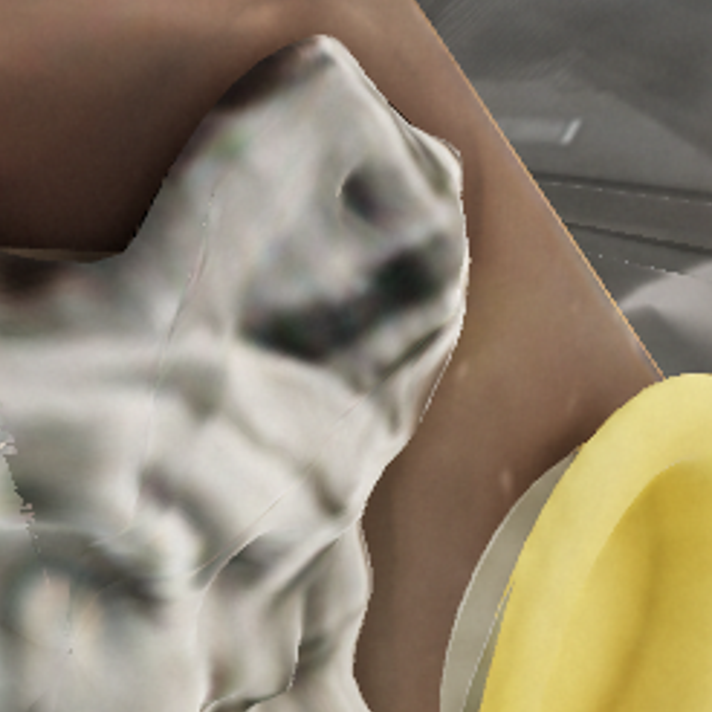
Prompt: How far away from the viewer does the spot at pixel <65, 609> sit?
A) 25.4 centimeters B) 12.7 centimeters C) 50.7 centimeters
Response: B

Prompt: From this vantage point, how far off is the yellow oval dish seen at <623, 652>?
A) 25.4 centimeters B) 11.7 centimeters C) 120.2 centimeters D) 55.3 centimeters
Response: B

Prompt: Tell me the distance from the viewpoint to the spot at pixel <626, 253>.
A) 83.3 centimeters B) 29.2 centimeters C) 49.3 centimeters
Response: C

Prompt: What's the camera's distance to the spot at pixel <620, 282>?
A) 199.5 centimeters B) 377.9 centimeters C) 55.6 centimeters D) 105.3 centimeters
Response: C

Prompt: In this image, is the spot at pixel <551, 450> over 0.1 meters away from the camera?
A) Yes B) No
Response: A

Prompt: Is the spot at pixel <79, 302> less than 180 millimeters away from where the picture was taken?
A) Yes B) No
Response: A

